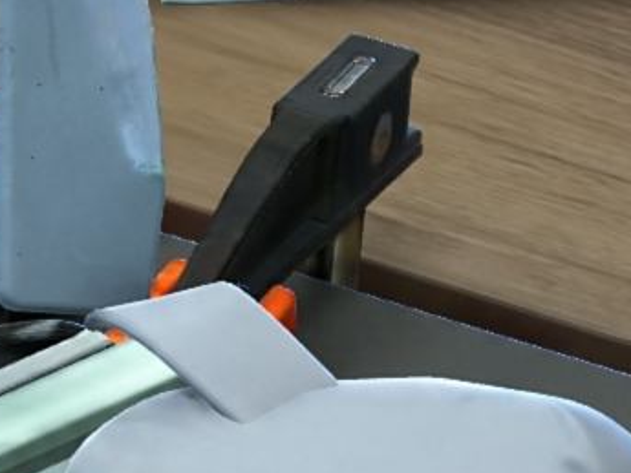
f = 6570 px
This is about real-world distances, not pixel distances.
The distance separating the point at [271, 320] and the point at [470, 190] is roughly 27 cm.
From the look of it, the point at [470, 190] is 142 cm from the camera.
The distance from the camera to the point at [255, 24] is 147 cm.
